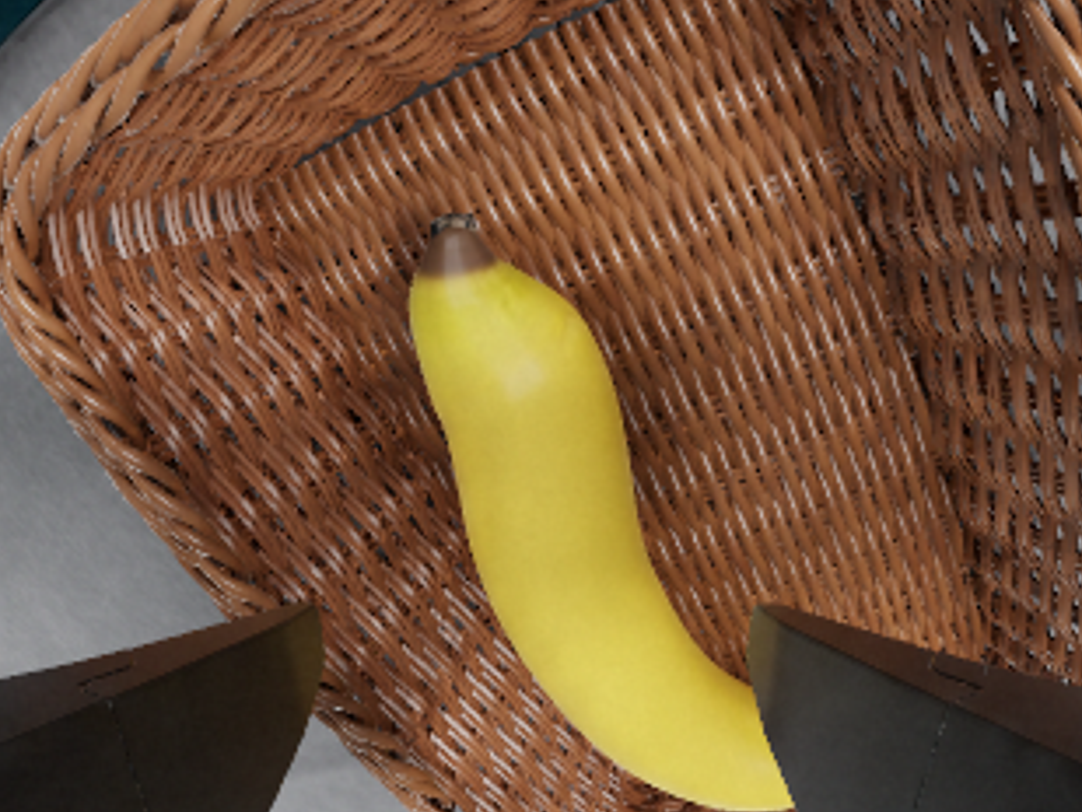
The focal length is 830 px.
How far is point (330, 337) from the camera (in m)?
0.192
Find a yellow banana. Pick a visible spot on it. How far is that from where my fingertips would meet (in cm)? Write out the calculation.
Where the fingertips would meet: at (534, 629), depth ≈ 11.8 cm
Yellow banana: at (484, 386), depth ≈ 15.2 cm
Forward = object depth - fingertip depth = 15.2 - 11.8 = 3.4 cm
Right of the fingertips ≈ -1.0 cm
Down from the fingertips ≈ -3.8 cm
Total distance = sqrt(forward^2 + right^2 + down^2) = sqrt(3.4^2 + (-1.0)^2 + (-3.8)^2) = 5.2 cm
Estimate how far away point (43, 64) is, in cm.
17.2
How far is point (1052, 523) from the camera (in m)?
0.167
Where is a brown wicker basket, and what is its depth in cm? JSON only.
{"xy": [796, 320], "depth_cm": 17.9}
